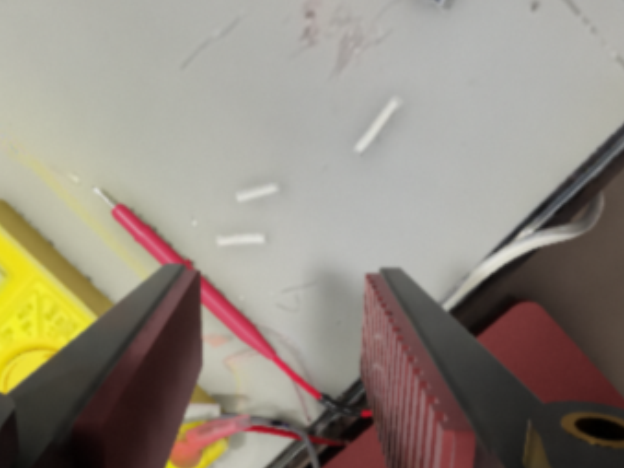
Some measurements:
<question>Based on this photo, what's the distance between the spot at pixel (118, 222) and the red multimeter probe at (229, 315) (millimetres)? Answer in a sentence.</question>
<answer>My estimate is 53mm.</answer>
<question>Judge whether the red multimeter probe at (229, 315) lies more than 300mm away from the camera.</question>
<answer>no</answer>
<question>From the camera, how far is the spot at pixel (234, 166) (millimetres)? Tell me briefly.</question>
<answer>Maybe 231mm.</answer>
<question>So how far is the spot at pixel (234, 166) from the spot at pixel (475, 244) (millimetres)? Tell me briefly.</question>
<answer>About 93mm.</answer>
